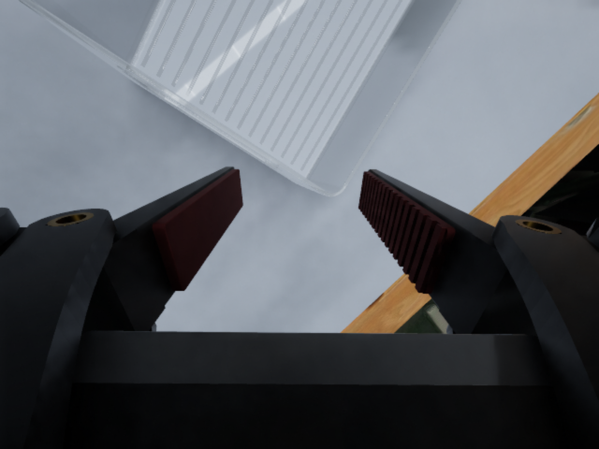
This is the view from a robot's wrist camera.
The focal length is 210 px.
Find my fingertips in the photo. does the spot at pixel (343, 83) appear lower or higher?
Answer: Higher.
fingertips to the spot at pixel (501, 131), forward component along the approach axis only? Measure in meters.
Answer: 0.125 m.
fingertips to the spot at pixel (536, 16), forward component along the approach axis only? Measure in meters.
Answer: 0.147 m.
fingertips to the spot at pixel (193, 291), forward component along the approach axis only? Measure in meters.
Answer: 0.028 m.
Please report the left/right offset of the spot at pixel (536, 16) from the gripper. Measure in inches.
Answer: Right: 9.0 in.
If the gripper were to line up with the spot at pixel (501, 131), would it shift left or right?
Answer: Right.
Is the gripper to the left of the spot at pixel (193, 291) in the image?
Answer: No.
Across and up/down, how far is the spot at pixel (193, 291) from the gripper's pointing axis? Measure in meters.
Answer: Left: 0.100 m, down: 0.107 m.
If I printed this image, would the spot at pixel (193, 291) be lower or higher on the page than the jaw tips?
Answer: Lower.
